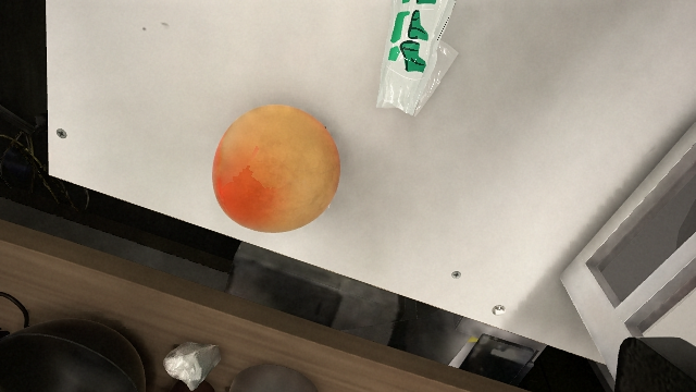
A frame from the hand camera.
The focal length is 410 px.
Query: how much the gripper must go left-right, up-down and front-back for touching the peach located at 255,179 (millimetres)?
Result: 39 mm to the left, 13 mm up and 134 mm forward
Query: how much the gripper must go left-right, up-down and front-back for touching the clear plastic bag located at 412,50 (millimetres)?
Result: 39 mm to the right, 77 mm up and 157 mm forward
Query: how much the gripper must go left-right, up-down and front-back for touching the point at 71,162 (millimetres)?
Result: 191 mm to the left, 13 mm up and 229 mm forward
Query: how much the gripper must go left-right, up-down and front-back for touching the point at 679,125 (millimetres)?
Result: 202 mm to the right, 39 mm up and 183 mm forward
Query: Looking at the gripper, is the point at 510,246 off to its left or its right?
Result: Right
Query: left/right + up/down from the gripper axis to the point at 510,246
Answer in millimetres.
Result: 123 mm to the right and 46 mm down
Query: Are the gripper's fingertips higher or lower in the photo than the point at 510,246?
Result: Lower
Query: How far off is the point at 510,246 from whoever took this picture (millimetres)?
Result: Roughly 297 mm
